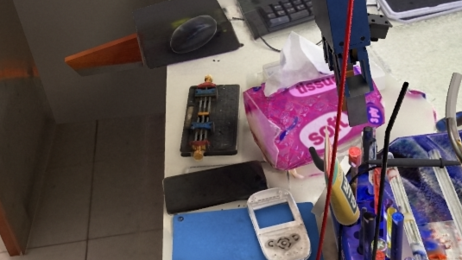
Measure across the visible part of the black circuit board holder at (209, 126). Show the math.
Actual span ≈ 9.6 cm
Opposite edges: (184, 115), (239, 123)
Span in pixels = √((239 - 184)² + (123 - 115)²) = 56 px
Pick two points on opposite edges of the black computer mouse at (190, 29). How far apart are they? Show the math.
Actual span ≈ 6.3 cm
Opposite edges: (186, 20), (200, 47)
Span in pixels = √((200 - 186)² + (47 - 20)²) = 30 px
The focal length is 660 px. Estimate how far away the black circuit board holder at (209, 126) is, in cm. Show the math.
Depth = focal length × actual span / span in pixels = 660 × 9.6 / 56 = 113.1 cm
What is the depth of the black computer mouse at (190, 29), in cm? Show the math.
Depth = focal length × actual span / span in pixels = 660 × 6.3 / 30 = 138.6 cm
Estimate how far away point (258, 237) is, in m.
0.90
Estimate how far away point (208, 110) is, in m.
1.11
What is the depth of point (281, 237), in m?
0.89
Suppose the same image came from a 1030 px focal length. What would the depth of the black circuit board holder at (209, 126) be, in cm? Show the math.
Depth = focal length × actual span / span in pixels = 1030 × 9.6 / 56 = 176.6 cm
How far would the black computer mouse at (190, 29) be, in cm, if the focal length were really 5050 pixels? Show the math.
Depth = focal length × actual span / span in pixels = 5050 × 6.3 / 30 = 1060.5 cm
